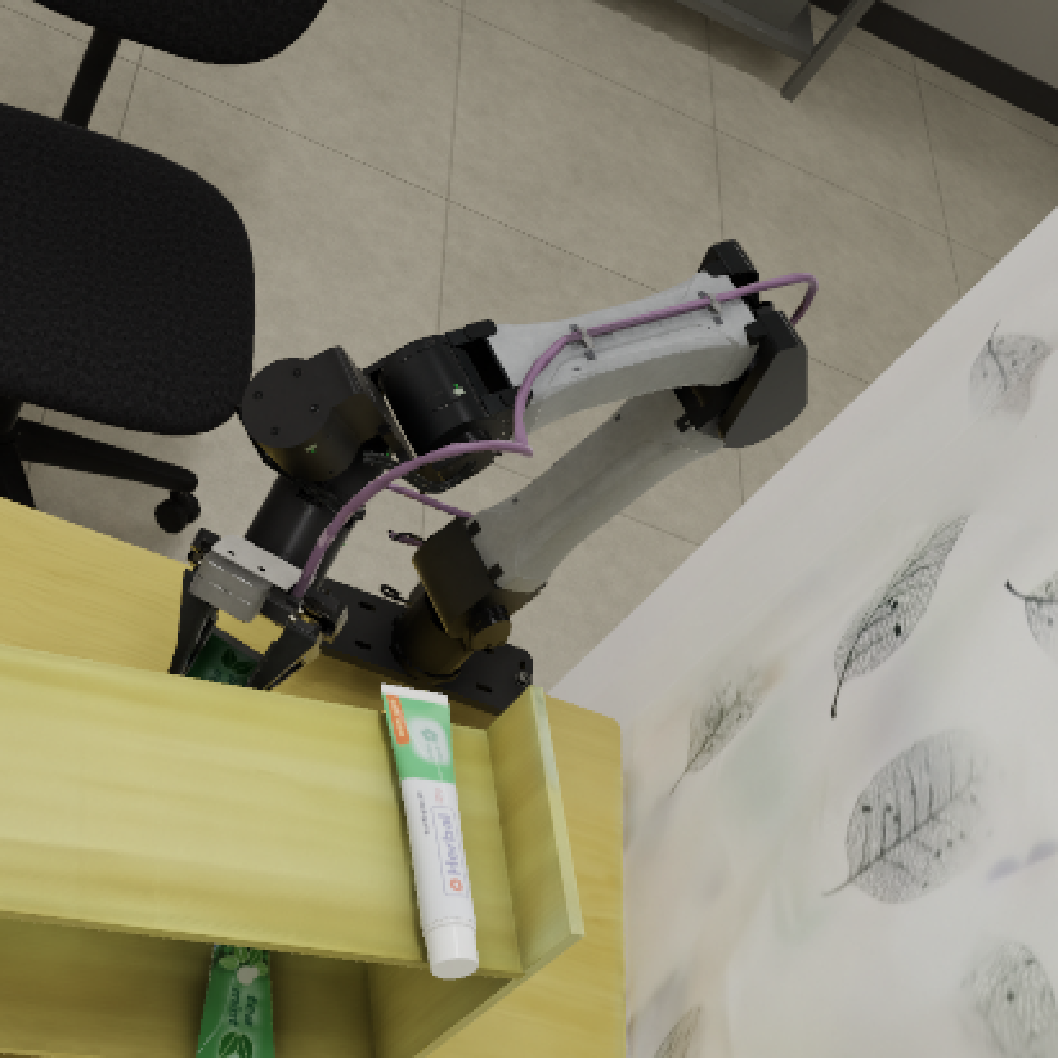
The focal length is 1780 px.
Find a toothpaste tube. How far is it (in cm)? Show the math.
Pixel: (250, 1054)
Endpoints: (204, 1015), (272, 1015)
Apparent size = 272 − 204 = 68 px
Real size ≈ 4.1 cm
Depth = focal length × real size ÷ apparent size = 1780 × 4.1 ÷ 68 = 107.3 cm
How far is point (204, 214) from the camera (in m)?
2.155
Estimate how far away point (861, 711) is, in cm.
121.1
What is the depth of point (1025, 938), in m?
1.011
